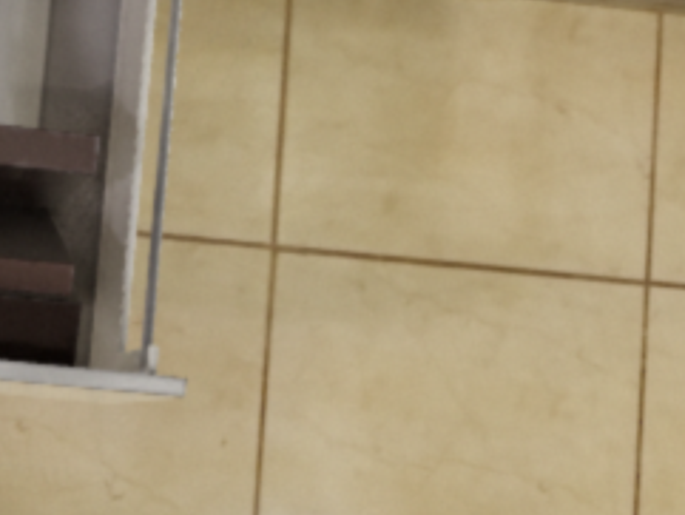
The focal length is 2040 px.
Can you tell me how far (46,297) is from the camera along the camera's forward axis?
136.1 cm

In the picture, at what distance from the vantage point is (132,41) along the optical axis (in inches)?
60.28

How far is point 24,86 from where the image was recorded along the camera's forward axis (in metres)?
1.583

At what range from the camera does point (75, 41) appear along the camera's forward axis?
1.597 meters

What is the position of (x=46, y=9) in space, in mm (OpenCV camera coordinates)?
(-232, -195, 1593)

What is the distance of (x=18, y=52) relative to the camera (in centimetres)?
158.4

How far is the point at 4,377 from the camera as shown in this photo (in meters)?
1.279

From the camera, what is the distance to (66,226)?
5.192 ft

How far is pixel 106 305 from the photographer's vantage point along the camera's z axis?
152.1cm

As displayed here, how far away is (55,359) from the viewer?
1.365 metres
